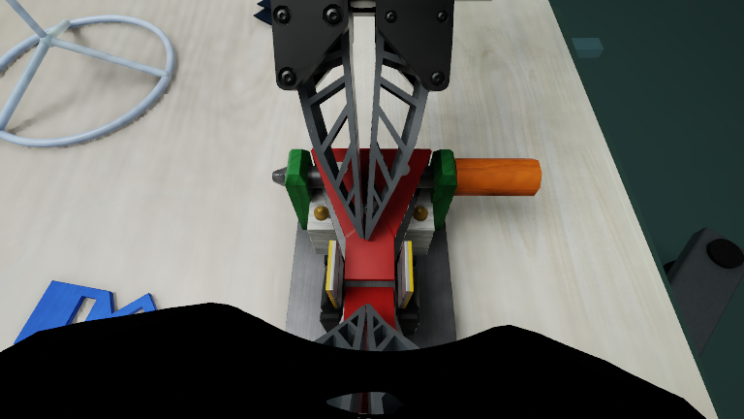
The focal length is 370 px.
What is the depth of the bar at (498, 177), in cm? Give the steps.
Physical size ≈ 3.9 cm
Edge pixels: (456, 177), (541, 177)
Apparent size = 541 − 456 = 85 px
Depth = focal length × physical size ÷ apparent size = 370 × 3.9 ÷ 85 = 17.0 cm
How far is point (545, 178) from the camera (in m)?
0.24
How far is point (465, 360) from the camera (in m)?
0.02
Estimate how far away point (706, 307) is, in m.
0.64
